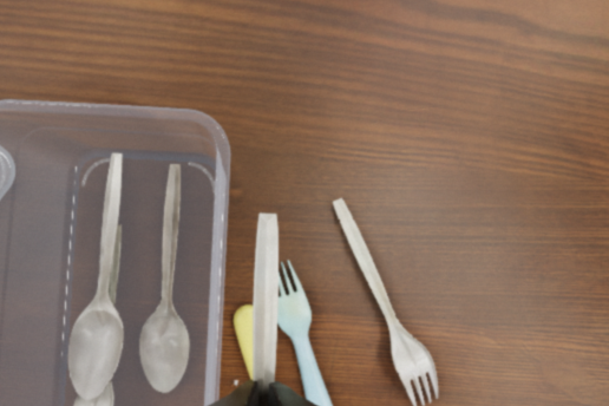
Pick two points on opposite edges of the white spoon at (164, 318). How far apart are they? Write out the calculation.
True span ≈ 13.5 cm
Opposite edges: (164, 205), (164, 392)
Span in the image = 392 - 205 = 187 px
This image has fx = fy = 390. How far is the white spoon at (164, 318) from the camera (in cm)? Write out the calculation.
Distance = focal length · true span / span in the image = 390 · 13.5 / 187 = 28.2 cm
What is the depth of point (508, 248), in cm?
30.0
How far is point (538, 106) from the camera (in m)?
0.30
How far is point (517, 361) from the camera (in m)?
0.30
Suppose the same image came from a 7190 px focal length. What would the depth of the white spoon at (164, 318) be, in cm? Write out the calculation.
Distance = focal length · true span / span in the image = 7190 · 13.5 / 187 = 519.1 cm
